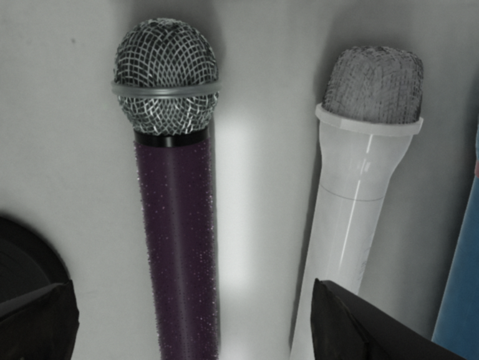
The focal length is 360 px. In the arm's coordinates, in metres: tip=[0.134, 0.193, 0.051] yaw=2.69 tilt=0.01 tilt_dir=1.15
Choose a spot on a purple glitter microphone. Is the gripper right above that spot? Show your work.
Purple glitter microphone: at (154, 52)
Spot straight below the gripper: (219, 156)
Gap right in the image ~ -0.024 m
Gap up in the image ~ 0.059 m
Image right, in the arm's axes = (cos(yaw), sin(yaw)) = (cos(2.69), sin(2.69)) = (-0.900, 0.436)
Image up, in the arm's axes = (-sin(yaw), cos(yaw)) = (-0.436, -0.900)
Move = gap right * image right + gap up * image up = -0.024 * (-0.900, 0.436) + 0.059 * (-0.436, -0.900) = (-0.004, -0.064) m
Target = tip + move = (0.134, 0.193) + (-0.004, -0.064) = (0.130, 0.129) m
Distance to move = sqrt((-0.004)**2 + (-0.064)**2) = 0.064 m
Lined up (within 0.02 m)? 0.064 >= 0.02, so no
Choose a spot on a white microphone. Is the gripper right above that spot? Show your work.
White microphone: at (357, 117)
Spot straight below the gripper: (219, 156)
Gap right in the image ~ 0.064 m
Gap up in the image ~ 0.033 m
Image right, in the arm's axes = (cos(yaw), sin(yaw)) = (cos(2.69), sin(2.69)) = (-0.900, 0.436)
Image up, in the arm's axes = (-sin(yaw), cos(yaw)) = (-0.436, -0.900)
Move = gap right * image right + gap up * image up = 0.064 * (-0.900, 0.436) + 0.033 * (-0.436, -0.900) = (-0.072, -0.002) m
Target = tip + move = (0.134, 0.193) + (-0.072, -0.002) = (0.062, 0.191) m
Distance to move = sqrt((-0.072)**2 + (-0.002)**2) = 0.072 m
Lined up (within 0.02 m)? 0.072 >= 0.02, so no
